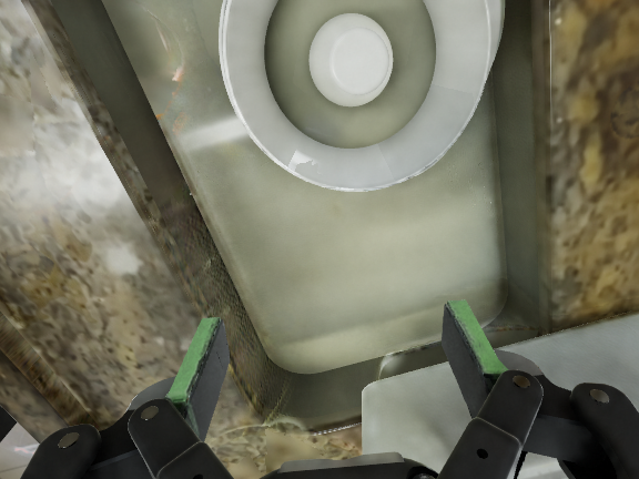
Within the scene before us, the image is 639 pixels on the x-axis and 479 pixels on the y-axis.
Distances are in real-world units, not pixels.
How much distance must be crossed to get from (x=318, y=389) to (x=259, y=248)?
0.600ft

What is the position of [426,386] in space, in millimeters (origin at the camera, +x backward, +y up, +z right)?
(-315, -129, 94)

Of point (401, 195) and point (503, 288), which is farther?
point (503, 288)

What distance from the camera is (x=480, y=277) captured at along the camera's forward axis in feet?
1.277

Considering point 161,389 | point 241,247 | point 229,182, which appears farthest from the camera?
point 241,247

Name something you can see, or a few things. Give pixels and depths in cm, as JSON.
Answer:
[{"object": "ring mould", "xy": [366, 170], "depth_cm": 30.0}, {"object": "sink basin", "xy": [115, 91], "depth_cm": 27.5}]

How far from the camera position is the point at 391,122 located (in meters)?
0.319

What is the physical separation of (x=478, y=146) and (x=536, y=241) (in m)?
0.099

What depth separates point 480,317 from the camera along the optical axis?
0.413m

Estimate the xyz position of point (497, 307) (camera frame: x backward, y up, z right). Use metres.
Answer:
(-0.407, -0.078, 0.204)

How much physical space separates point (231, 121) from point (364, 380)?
0.307 m

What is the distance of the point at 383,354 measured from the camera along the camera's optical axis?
1.430 feet

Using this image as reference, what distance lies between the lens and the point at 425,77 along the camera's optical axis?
0.303 meters

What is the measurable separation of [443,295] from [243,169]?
249 millimetres

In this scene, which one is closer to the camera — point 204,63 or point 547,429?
point 547,429

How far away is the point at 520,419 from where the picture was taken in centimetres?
9.1

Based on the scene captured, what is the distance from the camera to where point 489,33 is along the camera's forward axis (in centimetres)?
23.4

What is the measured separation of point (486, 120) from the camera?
318mm
